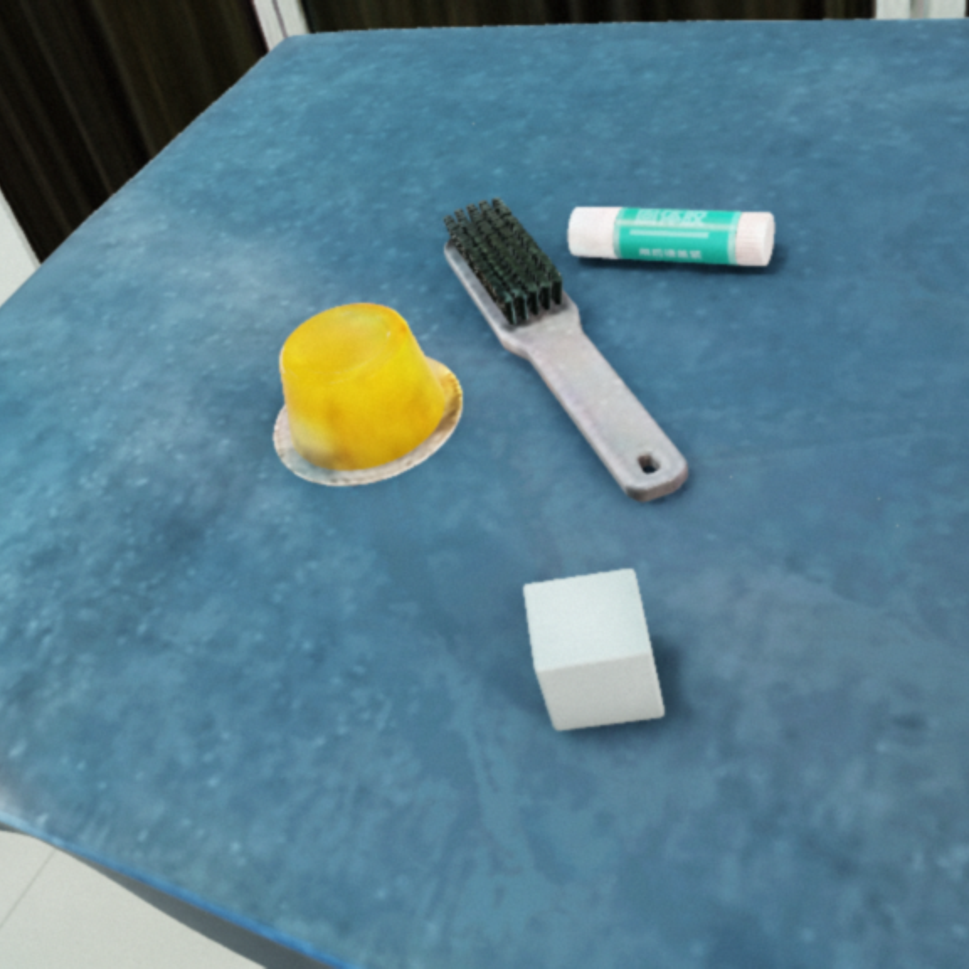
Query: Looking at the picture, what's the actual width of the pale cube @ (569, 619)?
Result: ~37 millimeters
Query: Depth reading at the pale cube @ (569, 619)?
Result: ~383 millimeters
